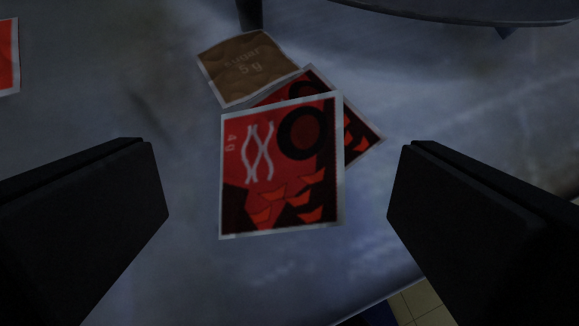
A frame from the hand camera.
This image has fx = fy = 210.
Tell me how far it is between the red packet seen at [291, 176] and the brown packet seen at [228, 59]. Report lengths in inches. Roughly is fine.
About 3 inches, straight-line.

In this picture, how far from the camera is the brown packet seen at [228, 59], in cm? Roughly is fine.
The camera is 12 centimeters from the brown packet seen at [228, 59].

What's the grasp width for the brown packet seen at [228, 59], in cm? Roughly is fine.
Something like 4 centimeters.

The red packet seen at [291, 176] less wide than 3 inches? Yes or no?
yes

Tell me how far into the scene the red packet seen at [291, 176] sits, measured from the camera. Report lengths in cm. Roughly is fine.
I'd estimate 10 centimeters.

